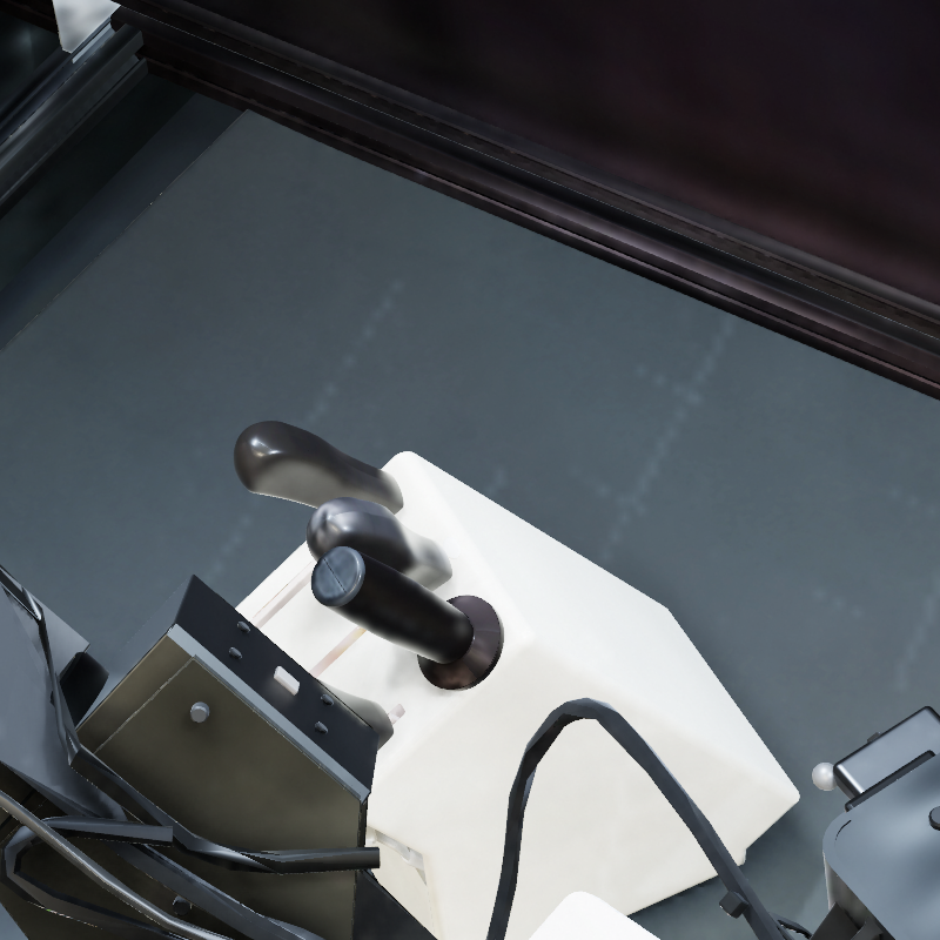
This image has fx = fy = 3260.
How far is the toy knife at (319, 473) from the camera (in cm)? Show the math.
Actual span: about 1.6 cm
Edge pixels: (312, 506), (327, 441)
Span in pixels = sqrt((327 - 312)^2 + (506 - 441)^2) = 67 px
Depth = focal length * actual span / span in pixels = 3260 * 1.6 / 67 = 77.9 cm
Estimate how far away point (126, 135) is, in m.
1.096
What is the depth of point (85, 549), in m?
0.977
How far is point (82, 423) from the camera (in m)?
1.010
